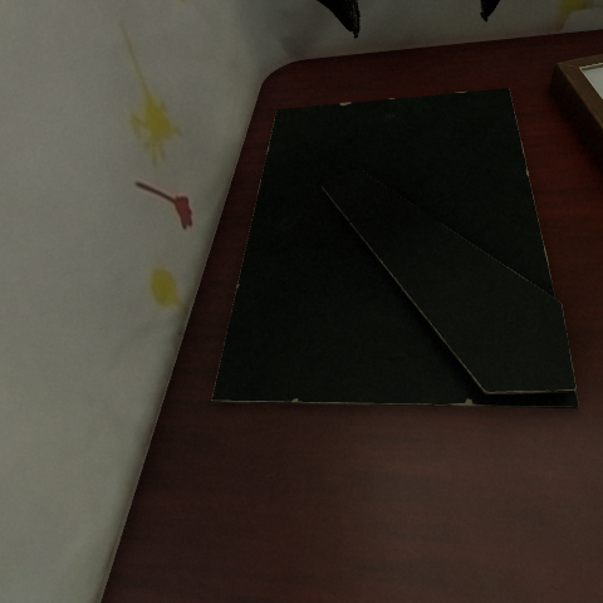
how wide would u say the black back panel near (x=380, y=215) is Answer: 20.3 cm
